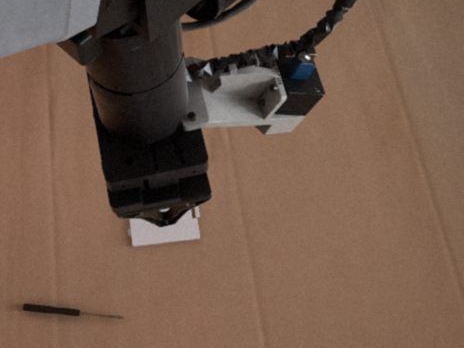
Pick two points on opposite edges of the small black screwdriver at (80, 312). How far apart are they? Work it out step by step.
Real size ≈ 8.6 cm
Edge pixels: (23, 306), (123, 318)
Size in pixels = √((123 - 23)² + (318 - 306)²) = 101 px
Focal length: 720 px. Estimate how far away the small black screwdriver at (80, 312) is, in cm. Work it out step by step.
Distance = focal length · real size / size in pixels = 720 · 8.6 / 101 = 61.3 cm
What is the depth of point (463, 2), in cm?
73.4
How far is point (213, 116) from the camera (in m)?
0.441
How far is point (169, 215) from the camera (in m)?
0.510
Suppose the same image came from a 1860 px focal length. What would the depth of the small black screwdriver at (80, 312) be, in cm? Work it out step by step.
Distance = focal length · real size / size in pixels = 1860 · 8.6 / 101 = 158.4 cm
